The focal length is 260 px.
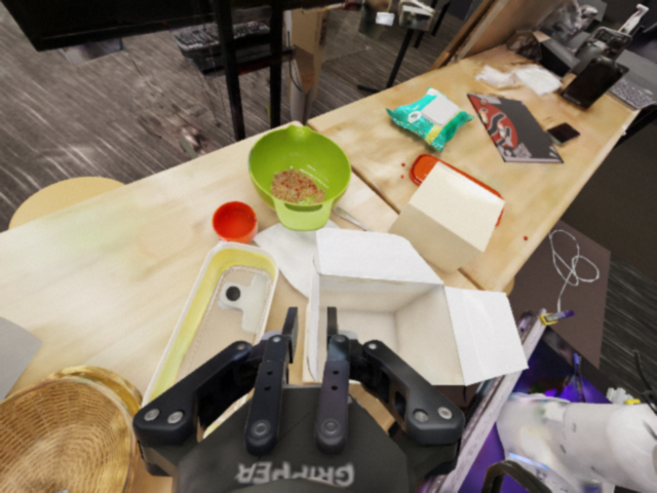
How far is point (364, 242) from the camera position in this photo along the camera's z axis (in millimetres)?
396

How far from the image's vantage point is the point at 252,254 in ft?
1.342

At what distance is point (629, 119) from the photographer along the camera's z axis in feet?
3.372

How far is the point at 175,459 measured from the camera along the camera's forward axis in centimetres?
9.8

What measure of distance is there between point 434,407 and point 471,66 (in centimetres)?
125.6

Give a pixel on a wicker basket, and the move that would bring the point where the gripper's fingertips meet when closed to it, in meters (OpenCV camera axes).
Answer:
(110, 421), offset (-0.235, 0.144, 0.098)

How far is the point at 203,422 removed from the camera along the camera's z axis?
12.3cm

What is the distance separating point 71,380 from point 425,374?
406 mm

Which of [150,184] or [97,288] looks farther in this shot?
[150,184]

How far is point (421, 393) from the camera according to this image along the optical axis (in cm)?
11.4

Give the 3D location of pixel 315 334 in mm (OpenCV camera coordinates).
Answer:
(-13, 87, 260)

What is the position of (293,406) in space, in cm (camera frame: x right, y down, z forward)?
(-1.5, 6.8, 11.1)

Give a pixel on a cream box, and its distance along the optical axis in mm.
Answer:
(442, 227), 450 mm

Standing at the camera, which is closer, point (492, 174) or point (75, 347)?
point (75, 347)

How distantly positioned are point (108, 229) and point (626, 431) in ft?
2.795

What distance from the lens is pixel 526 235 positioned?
2.018ft

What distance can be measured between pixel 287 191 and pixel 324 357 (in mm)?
315

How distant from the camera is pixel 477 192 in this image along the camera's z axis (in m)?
0.501

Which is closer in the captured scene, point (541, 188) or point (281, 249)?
point (281, 249)

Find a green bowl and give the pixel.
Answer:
[301,150]
